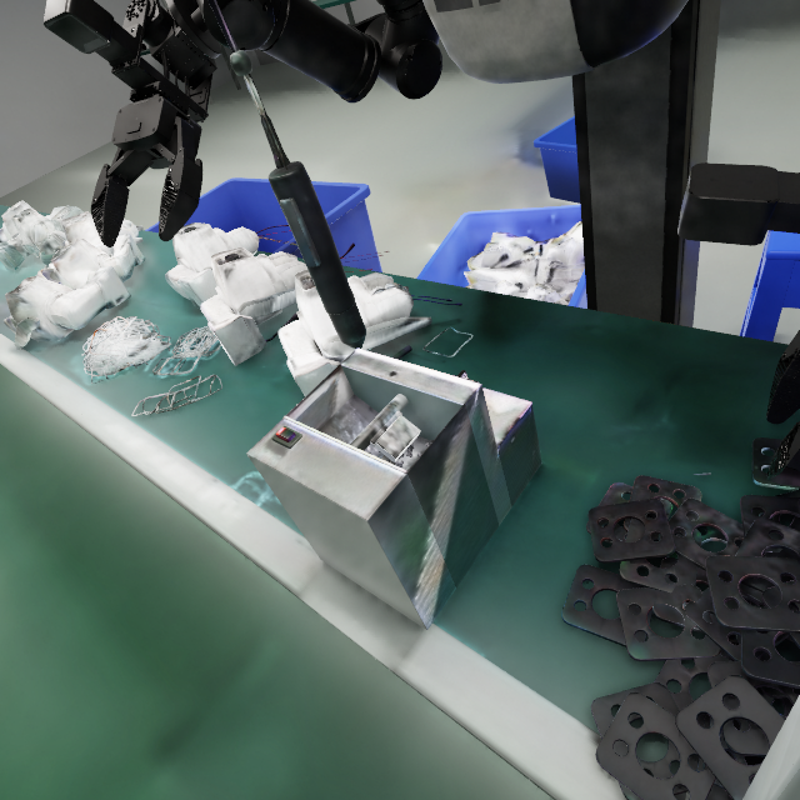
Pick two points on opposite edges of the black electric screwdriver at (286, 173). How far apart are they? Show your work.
Physical size ≈ 3.5 cm
Edges: (268, 181), (303, 166)
Size in pixels = √((303 − 268)² + (181 − 166)²) = 38 px
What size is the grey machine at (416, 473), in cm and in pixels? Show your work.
Physical size ≈ 20.0 cm
Edges: (304, 397), (497, 529)
Size in pixels = √((497 − 304)² + (529 − 397)²) = 234 px
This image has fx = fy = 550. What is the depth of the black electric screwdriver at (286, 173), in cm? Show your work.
Distance = focal length × physical size ÷ size in pixels = 550 × 3.5 ÷ 38 = 50.7 cm
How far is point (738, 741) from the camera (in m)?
0.32
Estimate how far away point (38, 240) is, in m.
1.41
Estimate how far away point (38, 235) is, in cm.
140.6
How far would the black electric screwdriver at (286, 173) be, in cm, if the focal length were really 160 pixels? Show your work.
Distance = focal length × physical size ÷ size in pixels = 160 × 3.5 ÷ 38 = 14.7 cm
